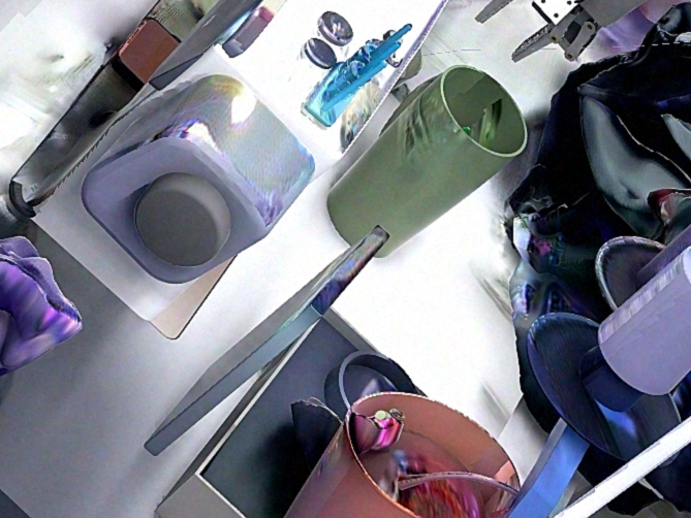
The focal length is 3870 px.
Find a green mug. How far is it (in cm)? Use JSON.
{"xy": [421, 154], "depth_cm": 315.6}
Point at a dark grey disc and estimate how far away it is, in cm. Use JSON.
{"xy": [180, 231], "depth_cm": 281.4}
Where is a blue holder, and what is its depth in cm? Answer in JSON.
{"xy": [331, 108], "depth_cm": 289.6}
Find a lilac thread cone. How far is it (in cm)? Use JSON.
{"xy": [664, 327], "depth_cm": 271.3}
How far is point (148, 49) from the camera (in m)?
3.197
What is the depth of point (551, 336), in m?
2.796
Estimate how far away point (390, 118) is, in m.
3.275
